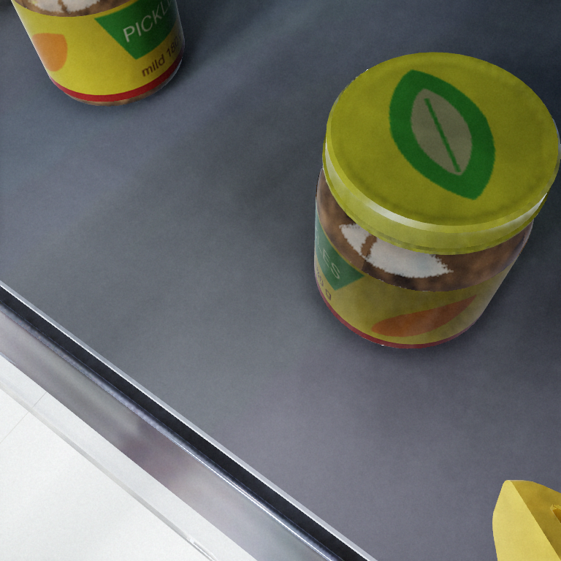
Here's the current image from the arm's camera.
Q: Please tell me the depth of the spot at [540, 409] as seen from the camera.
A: About 20.8 cm from the camera.
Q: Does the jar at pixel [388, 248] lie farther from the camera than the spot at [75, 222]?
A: Nope.
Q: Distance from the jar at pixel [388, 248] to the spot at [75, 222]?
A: approx 14.6 cm
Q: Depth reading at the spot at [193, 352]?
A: Looks like 22.2 cm.
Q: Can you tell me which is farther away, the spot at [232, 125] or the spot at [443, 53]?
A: The spot at [232, 125].
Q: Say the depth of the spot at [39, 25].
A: Its depth is about 24.1 cm.
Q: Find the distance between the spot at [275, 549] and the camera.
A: The depth is 20.3 cm.
